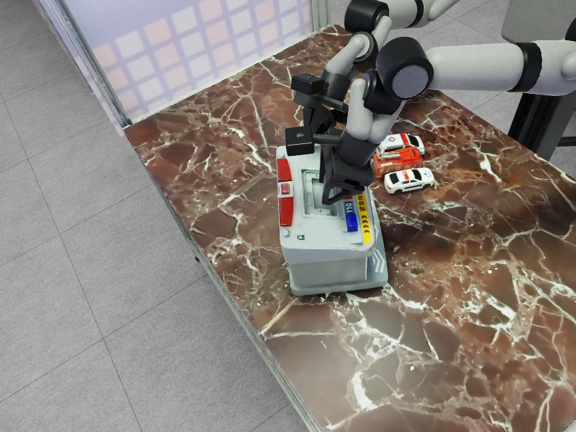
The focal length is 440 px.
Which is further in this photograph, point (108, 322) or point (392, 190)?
point (108, 322)

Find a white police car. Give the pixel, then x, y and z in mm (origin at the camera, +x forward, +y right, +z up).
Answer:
[394, 184], at (925, 221, 67)

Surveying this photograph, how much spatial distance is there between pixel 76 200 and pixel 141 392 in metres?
1.021

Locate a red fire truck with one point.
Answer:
[396,156]

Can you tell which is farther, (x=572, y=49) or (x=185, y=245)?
(x=185, y=245)

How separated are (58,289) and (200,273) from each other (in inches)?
23.35

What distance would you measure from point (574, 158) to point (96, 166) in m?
2.194

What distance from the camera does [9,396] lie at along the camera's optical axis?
1572 millimetres

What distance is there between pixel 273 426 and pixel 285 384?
0.627ft

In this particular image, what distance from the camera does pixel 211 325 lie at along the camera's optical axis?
64.28 inches

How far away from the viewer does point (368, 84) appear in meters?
0.614

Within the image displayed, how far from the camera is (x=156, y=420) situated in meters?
1.457

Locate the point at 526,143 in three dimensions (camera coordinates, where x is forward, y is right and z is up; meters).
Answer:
(1.252, 0.676, 0.204)

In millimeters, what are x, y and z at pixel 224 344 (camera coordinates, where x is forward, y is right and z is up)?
(1584, -228, -460)

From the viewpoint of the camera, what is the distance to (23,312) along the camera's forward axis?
1.772 metres

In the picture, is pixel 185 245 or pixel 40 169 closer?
pixel 185 245

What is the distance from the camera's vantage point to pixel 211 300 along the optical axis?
1.696 metres

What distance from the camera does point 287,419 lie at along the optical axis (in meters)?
1.406

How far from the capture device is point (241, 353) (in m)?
1.555
